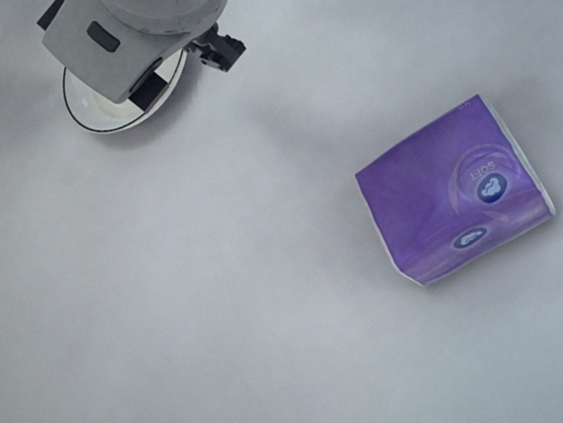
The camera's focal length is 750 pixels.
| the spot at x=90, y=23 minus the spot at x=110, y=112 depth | -15.7 inches |
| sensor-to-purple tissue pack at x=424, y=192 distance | 22.6 inches |
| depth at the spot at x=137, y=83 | 19.1 inches |
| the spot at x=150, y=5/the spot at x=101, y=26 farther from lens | the spot at x=101, y=26 |
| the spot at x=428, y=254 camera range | 22.5 inches |
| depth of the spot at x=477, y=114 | 22.5 inches |
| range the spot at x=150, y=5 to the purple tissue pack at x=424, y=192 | 10.8 inches |
